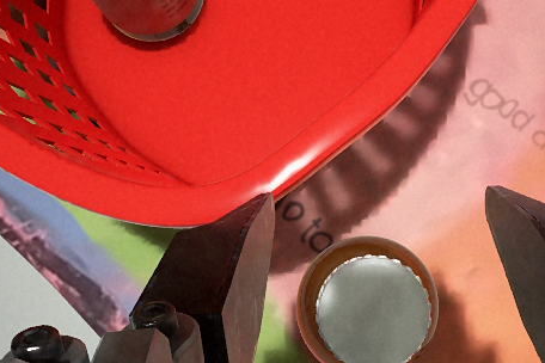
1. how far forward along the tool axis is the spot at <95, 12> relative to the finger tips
17.7 centimeters
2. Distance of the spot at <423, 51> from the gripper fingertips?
4.6 centimeters
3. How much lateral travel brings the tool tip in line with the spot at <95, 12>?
Left by 12.6 centimeters
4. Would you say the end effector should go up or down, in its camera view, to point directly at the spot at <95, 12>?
Up
